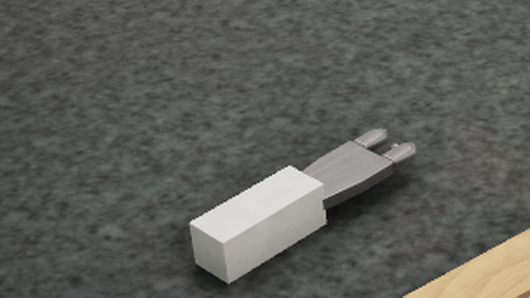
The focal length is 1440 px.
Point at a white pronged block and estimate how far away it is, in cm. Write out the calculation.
Pixel: (260, 216)
Edge pixels: (284, 167), (320, 228)
Size in pixels = √((320 - 284)² + (228 - 167)²) = 71 px
Physical size ≈ 1.4 cm
Depth = focal length · physical size / size in pixels = 1440 · 1.4 / 71 = 28.4 cm
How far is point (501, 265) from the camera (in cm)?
26.9
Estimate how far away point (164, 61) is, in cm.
34.2
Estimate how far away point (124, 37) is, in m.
0.35
